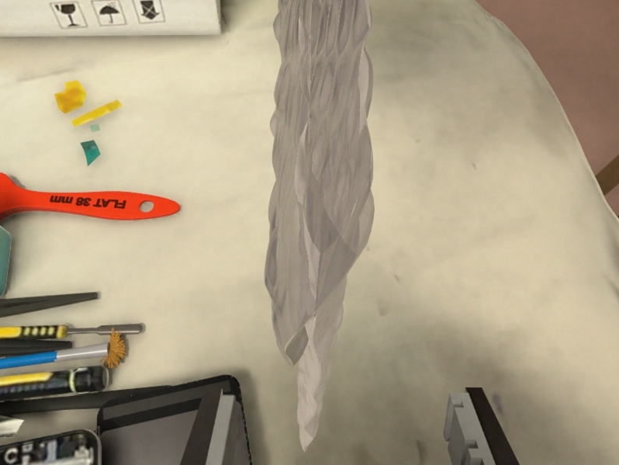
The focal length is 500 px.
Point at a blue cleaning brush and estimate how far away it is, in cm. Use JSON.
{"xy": [116, 348], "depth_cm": 28.5}
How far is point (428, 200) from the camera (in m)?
0.350
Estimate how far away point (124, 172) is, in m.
0.352
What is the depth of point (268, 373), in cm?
28.8
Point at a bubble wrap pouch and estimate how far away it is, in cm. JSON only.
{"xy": [310, 195], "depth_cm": 4.5}
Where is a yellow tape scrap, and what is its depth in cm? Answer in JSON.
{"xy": [72, 99], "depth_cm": 37.5}
